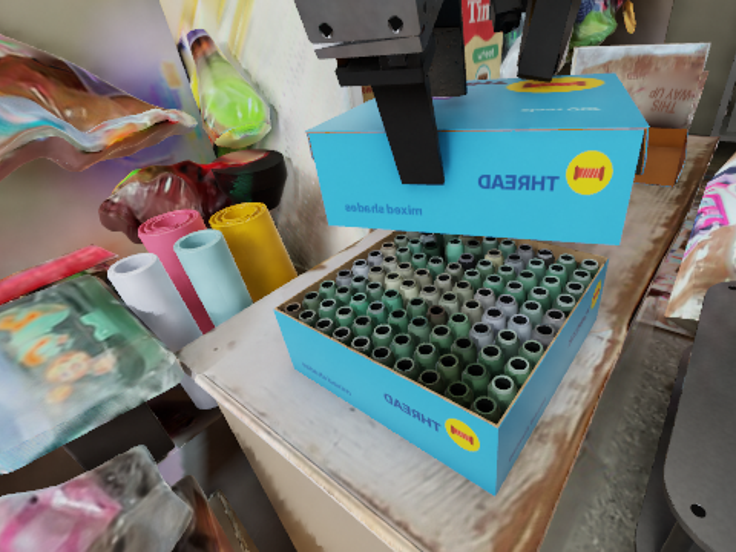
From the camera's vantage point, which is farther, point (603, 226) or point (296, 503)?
point (296, 503)

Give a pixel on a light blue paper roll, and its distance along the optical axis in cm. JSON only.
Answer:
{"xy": [218, 298], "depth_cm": 42.0}

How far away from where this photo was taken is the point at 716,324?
52.9cm

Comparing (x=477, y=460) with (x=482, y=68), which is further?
(x=482, y=68)

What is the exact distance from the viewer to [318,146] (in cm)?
25.6

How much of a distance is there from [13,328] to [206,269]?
14.9cm

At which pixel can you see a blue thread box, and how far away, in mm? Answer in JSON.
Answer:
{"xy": [460, 440], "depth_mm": 220}

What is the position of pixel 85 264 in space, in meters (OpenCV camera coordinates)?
(-0.266, -0.011, 0.415)

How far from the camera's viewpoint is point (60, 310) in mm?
378

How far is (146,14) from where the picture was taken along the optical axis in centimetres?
61.2

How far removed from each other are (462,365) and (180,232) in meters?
0.339

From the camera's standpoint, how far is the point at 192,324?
0.430 metres

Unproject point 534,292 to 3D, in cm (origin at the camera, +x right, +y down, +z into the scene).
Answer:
(12.3, 1.2, 28.3)

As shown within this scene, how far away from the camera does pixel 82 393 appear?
32.7 centimetres

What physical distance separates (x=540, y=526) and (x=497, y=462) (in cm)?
4.3

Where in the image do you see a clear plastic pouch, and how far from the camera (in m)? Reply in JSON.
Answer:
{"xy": [46, 365], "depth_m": 0.342}

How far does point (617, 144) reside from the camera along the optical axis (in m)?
0.185

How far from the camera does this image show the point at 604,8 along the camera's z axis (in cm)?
82.3

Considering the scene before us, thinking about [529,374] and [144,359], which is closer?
[529,374]

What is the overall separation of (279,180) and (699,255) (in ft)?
2.801
